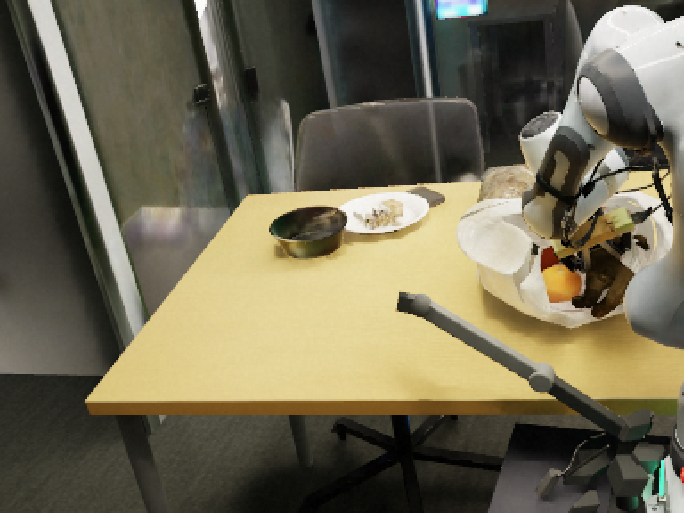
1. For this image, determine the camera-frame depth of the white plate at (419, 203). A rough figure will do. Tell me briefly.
That's 206 centimetres.
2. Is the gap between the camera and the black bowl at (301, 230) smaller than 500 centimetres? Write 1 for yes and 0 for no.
1
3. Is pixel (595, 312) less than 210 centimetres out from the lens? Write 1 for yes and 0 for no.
1
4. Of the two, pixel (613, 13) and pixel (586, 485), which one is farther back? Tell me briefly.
Pixel (586, 485) is further away.
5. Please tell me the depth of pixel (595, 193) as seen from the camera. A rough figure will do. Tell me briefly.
It's about 129 centimetres away.
